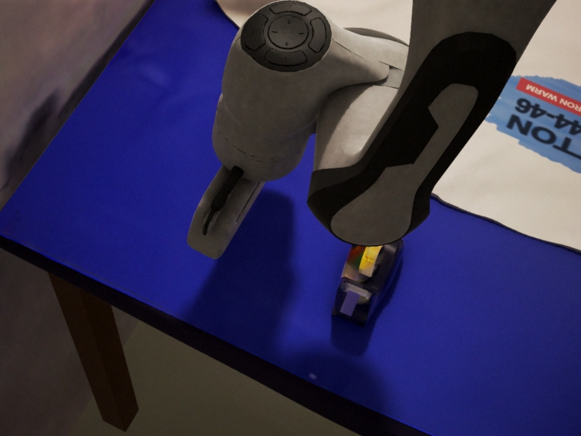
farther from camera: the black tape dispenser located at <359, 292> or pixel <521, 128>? pixel <521, 128>
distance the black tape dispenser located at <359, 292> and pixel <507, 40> 390 mm
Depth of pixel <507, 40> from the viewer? 689 mm
